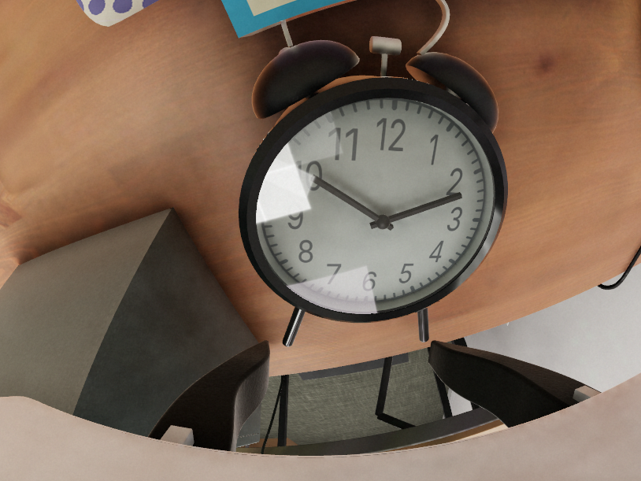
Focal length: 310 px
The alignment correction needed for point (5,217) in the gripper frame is 0.247 m left and 0.071 m up.
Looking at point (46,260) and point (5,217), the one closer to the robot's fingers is point (46,260).
